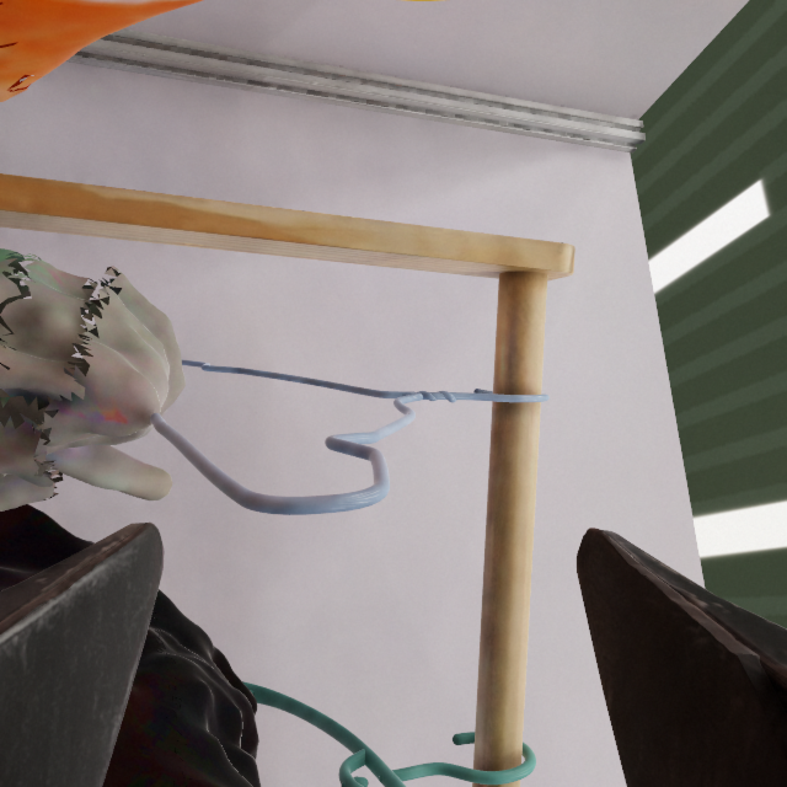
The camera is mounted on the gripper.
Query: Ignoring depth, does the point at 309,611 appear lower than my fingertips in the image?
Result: yes
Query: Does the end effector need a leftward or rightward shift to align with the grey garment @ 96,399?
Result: left
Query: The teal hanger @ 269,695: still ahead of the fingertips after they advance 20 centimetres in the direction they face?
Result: no
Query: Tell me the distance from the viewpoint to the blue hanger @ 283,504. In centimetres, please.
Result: 15.4 centimetres
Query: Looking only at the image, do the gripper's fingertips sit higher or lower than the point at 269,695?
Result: higher
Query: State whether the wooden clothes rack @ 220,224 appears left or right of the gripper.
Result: left
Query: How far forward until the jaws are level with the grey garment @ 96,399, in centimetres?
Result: 9.4 centimetres
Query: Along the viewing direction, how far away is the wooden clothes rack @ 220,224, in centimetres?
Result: 34.2 centimetres
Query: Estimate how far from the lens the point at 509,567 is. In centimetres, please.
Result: 40.6 centimetres
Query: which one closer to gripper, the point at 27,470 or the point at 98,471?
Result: the point at 27,470
